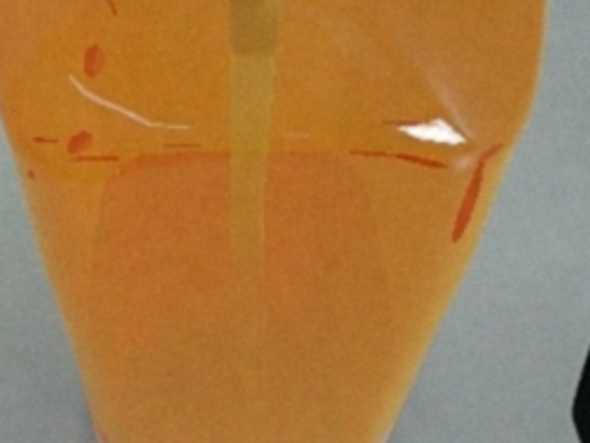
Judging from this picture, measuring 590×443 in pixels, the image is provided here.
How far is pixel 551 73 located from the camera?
39.5cm

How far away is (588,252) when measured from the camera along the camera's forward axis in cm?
34.1

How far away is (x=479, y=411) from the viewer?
30.0 centimetres

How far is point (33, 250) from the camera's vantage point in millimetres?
323

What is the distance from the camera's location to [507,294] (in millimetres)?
328

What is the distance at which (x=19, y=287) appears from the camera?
1.027ft

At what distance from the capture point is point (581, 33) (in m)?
0.41

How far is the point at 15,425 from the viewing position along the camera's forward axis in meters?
0.28

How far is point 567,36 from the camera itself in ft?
1.34
